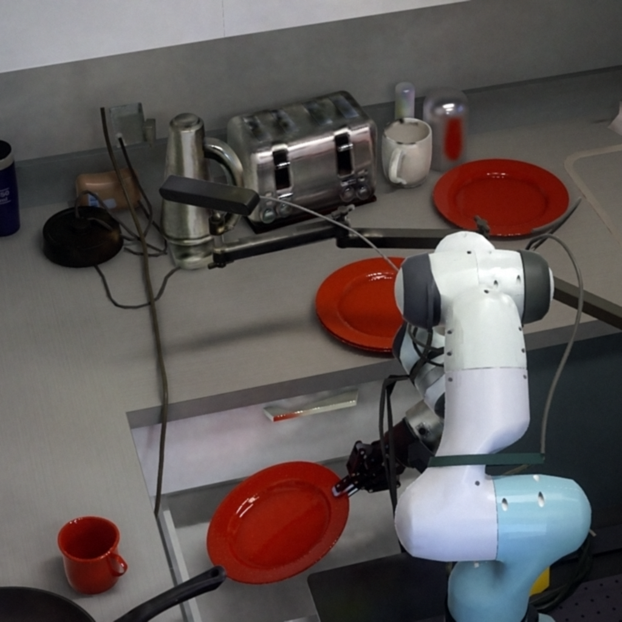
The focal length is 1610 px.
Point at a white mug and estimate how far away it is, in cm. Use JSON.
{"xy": [406, 172], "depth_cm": 315.6}
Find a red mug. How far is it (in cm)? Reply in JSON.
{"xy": [88, 553], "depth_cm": 242.8}
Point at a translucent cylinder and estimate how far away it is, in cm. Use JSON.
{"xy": [403, 97], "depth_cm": 316.5}
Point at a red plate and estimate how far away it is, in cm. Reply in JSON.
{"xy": [273, 510], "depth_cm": 278.2}
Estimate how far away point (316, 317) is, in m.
2.88
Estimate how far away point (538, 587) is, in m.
2.50
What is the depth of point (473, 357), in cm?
210.4
